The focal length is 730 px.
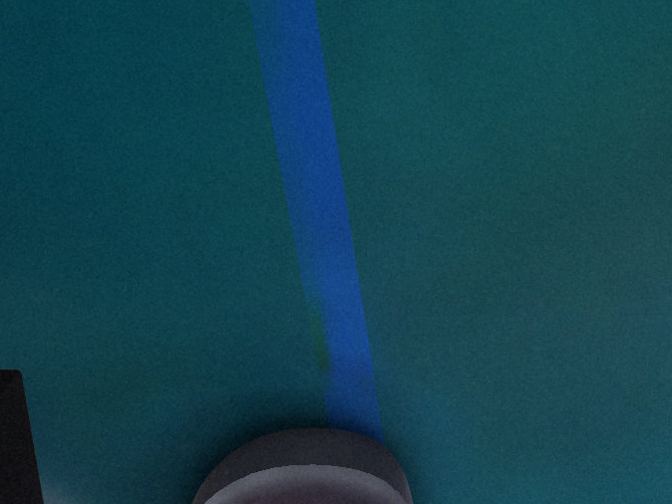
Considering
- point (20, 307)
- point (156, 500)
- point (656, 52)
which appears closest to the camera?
point (656, 52)

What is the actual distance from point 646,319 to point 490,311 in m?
0.037

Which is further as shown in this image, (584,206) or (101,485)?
(101,485)

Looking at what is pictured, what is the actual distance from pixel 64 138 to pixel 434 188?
8.1 centimetres

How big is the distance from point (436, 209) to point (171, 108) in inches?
2.42

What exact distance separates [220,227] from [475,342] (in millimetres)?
66

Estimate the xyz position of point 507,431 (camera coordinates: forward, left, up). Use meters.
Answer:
(0.184, -0.043, -0.045)

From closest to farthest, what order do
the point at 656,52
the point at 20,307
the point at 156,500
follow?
the point at 656,52 → the point at 20,307 → the point at 156,500

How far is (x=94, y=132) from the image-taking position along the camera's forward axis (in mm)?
156

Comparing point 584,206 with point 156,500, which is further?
point 156,500

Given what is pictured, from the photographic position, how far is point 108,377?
17.8 cm

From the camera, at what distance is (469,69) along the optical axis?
0.151 meters

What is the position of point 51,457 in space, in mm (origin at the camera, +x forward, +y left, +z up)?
(187, 74, -53)

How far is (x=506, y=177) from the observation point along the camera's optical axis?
160 millimetres

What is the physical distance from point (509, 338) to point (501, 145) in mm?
47

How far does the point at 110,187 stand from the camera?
160 mm

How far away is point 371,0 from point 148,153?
57 millimetres

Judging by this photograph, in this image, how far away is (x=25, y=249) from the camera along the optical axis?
16.6cm

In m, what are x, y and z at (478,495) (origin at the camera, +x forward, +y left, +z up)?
(0.191, -0.037, -0.064)

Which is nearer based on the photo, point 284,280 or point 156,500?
point 284,280

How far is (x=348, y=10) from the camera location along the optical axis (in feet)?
0.481

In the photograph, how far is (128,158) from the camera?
15.8cm

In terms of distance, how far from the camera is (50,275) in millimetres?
168
